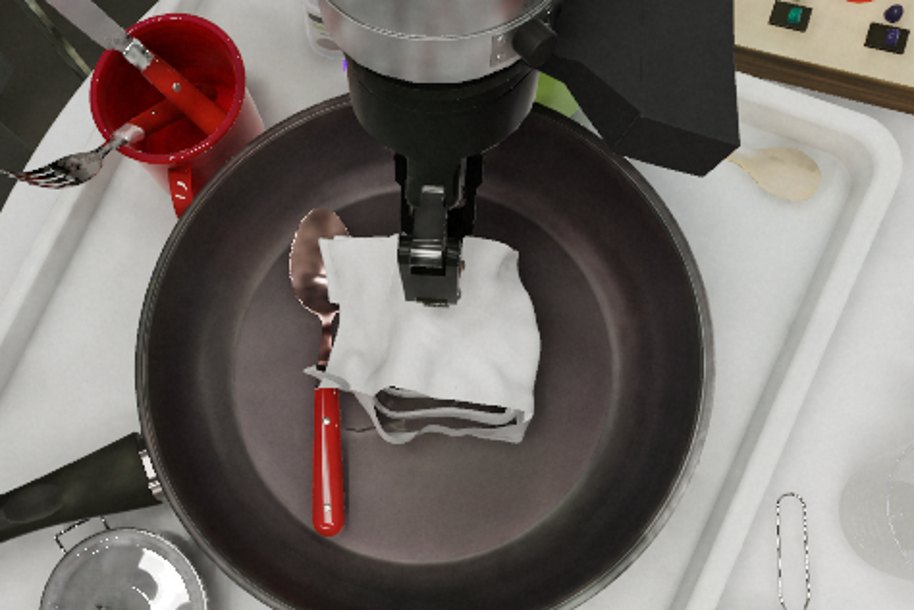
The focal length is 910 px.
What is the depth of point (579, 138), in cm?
50.0
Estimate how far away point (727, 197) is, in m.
0.539
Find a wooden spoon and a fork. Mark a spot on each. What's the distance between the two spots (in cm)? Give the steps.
Wooden spoon: pixel (789, 163), depth ≈ 53.6 cm
Fork: pixel (134, 132), depth ≈ 52.2 cm
Difference in the image plane ≈ 38.2 cm
Depth difference = 53.6 - 52.2 = 1.4 cm
Straight-line distance = √(difference in the image plane² + depth difference²) = √(38.2² + 1.4²) = 38.2 cm
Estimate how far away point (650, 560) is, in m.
0.513
